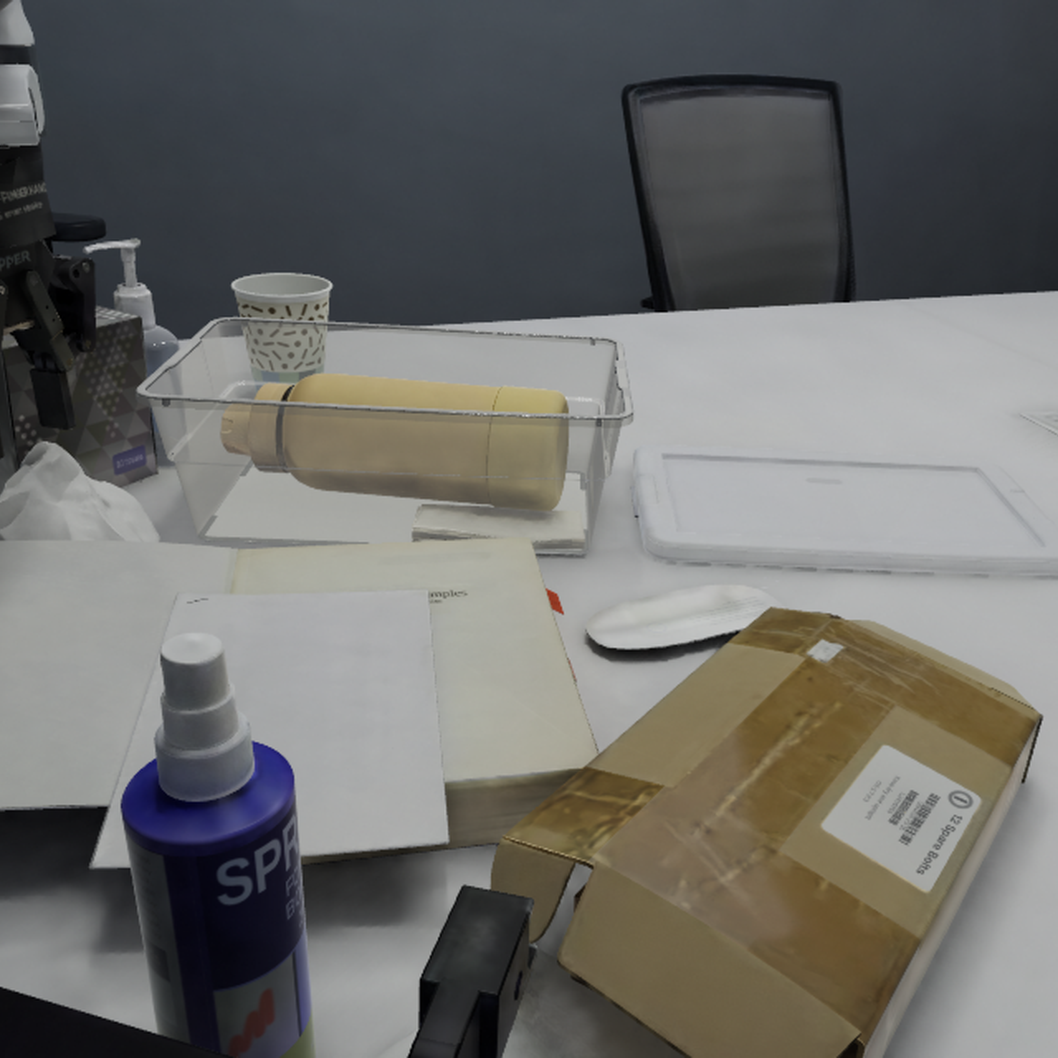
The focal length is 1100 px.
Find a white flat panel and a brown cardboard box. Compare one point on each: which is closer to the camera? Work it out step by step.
White flat panel: pixel (943, 529), depth ≈ 86.8 cm
Brown cardboard box: pixel (754, 936), depth ≈ 40.6 cm
Compare the depths: 40.6 < 86.8
Answer: brown cardboard box
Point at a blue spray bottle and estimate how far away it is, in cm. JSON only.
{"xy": [232, 934], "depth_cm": 34.0}
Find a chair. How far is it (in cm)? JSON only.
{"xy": [786, 223], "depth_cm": 195.8}
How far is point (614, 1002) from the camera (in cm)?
38.9
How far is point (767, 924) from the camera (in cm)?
41.2
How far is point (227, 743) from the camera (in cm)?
32.9
